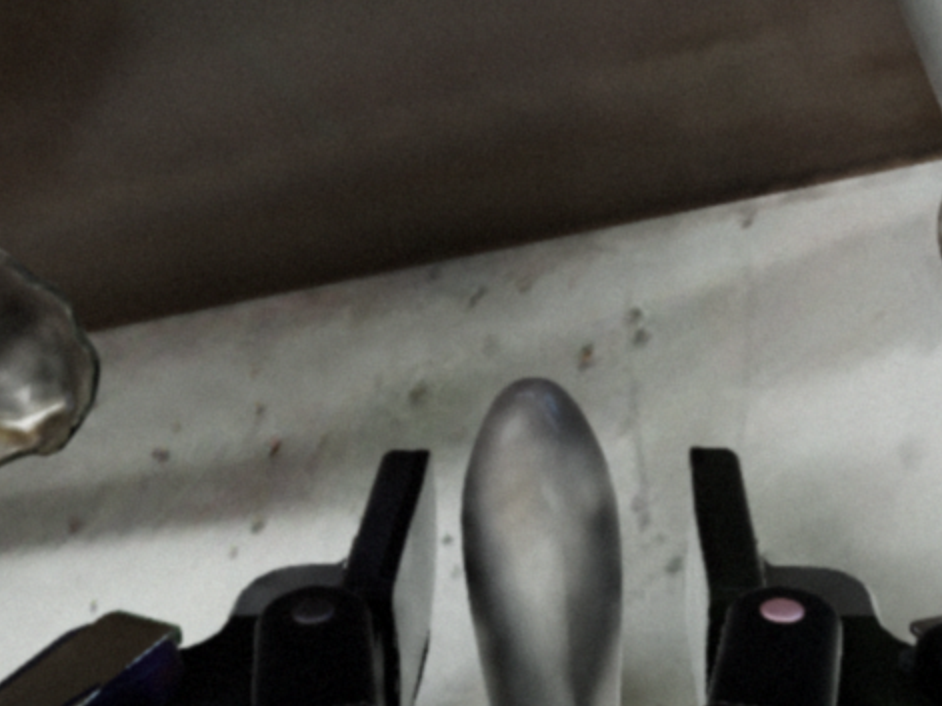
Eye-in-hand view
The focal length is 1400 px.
forward reach from the gripper tips to point (735, 83): 6.4 cm
end effector to point (405, 157) axial: 8.4 cm
gripper centering move for point (735, 83): right: 2.8 cm / up: 4.7 cm
point (405, 157) offset from gripper (L/R): left: 3.1 cm
point (563, 229) separation from fingertips: 9.7 cm
